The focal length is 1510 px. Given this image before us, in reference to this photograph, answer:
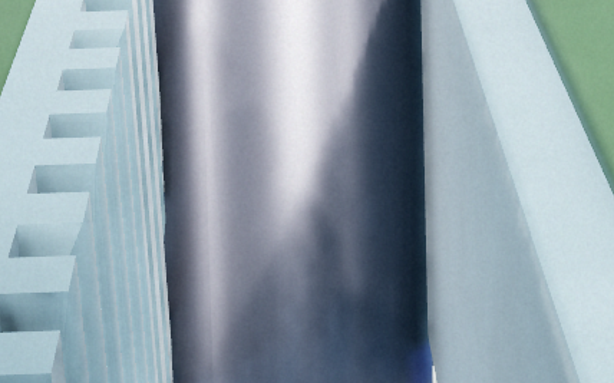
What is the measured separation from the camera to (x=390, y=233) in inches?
3.05

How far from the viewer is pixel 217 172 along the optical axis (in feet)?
0.247

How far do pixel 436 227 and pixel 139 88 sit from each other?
0.057 feet

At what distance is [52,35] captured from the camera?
60 millimetres

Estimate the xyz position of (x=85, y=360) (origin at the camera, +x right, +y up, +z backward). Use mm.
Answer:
(-7, -5, -46)

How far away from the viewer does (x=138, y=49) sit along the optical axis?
0.217ft

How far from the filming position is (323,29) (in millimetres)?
74

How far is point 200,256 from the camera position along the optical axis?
77mm

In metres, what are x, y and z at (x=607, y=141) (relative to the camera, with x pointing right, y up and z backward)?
(0.010, 0.002, -0.050)

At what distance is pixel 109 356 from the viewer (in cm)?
5.3

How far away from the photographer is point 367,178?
0.249 feet

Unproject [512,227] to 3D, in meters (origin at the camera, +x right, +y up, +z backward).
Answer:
(0.007, -0.001, -0.050)

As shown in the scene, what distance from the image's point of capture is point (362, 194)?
76 mm
